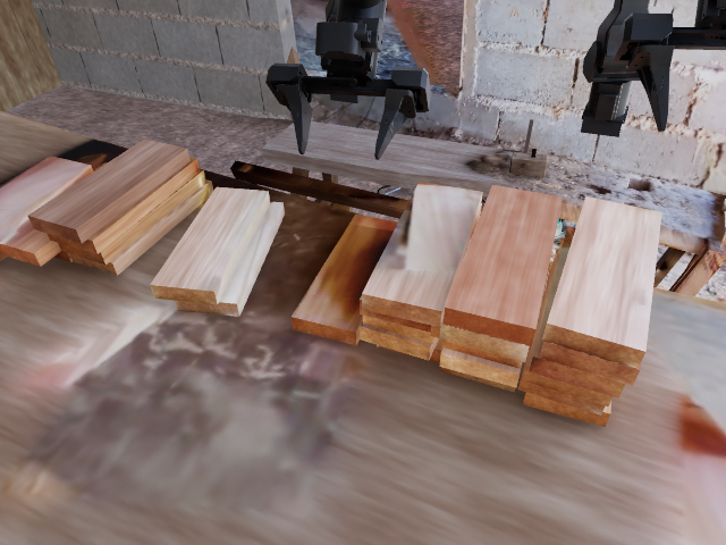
Q: Pixel [516, 208] and the reddish plank near [494, 278]: which of them is farther from the lens?
A: pixel [516, 208]
Q: Along the viewing direction, how far away is pixel [545, 386] in cm?
A: 49.1
Q: Tell me the distance between the camera and pixel [166, 226]. (in cm)
A: 73.6
Q: Which is farther out, pixel [390, 233] or pixel [311, 305]?
A: pixel [390, 233]
Q: How long would a straight line from pixel [390, 233] to the reddish plank near [494, 278] be in cm?
A: 23.7
Q: Tell me if pixel [447, 187] is beyond 100 cm from the camera. Write 1 for yes and 0 for no.
A: 0
